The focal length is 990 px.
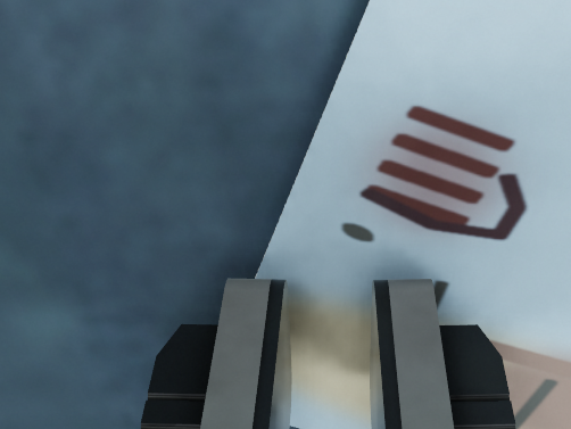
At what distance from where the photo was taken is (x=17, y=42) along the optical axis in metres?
0.104

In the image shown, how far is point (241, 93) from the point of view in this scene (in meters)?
0.105

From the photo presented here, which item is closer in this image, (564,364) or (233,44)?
(233,44)

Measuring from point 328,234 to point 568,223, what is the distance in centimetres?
2.7

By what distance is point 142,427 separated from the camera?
3.99 inches

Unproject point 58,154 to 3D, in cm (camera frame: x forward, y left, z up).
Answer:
(11.3, 2.5, 0.7)

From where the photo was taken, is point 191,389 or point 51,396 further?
point 51,396

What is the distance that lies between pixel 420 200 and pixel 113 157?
0.034 metres

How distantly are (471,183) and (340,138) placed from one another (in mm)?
15

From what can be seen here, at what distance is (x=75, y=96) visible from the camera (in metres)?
0.108

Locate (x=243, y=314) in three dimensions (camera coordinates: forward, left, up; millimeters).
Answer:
(108, 4, -11)

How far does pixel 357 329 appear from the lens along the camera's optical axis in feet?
0.401

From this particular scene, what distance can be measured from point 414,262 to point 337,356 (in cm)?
1.9

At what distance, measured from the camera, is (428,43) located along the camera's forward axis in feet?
0.314

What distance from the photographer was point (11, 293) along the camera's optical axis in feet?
0.420

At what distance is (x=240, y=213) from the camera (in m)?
0.115

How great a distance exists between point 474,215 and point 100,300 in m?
0.049

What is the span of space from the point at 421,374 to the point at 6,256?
5.5cm

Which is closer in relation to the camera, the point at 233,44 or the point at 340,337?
the point at 233,44

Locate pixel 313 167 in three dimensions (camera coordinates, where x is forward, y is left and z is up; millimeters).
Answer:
(107, -3, 5)

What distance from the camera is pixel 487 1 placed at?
0.092 meters
